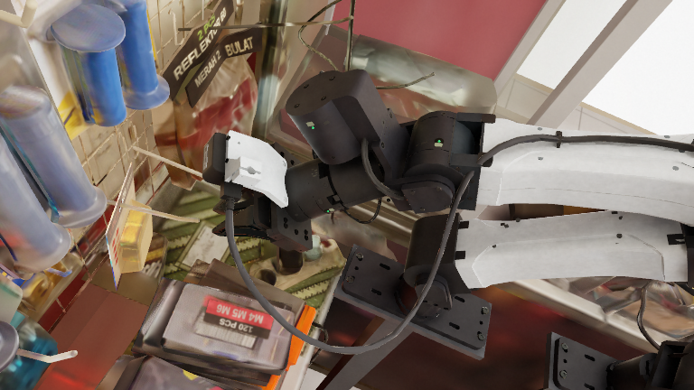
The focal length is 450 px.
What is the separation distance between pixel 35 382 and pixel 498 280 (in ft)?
1.577

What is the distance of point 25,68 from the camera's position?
30.4 cm

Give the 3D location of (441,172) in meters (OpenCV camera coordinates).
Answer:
(0.076, -0.018, 0.365)

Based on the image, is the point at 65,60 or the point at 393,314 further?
the point at 393,314

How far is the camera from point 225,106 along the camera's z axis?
23.39 inches

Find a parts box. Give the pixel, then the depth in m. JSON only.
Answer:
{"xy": [257, 346], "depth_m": 0.445}

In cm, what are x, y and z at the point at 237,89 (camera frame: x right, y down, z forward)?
(-14.7, -14.1, 60.7)

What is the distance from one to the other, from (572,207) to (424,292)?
575 mm

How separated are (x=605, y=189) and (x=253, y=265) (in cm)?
53.5

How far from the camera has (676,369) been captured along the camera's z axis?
1.793 feet

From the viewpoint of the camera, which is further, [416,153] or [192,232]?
[192,232]

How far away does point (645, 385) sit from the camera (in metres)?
0.540

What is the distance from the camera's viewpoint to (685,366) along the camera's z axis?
1.681 feet

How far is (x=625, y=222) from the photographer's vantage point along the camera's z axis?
406 millimetres

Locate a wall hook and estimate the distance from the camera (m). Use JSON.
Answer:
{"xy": [123, 204], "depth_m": 0.468}

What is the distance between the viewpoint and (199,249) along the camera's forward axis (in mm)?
762

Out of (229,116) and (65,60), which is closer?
(65,60)

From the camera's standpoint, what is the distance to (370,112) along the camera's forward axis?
0.365 meters

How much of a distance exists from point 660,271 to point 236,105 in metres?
0.536
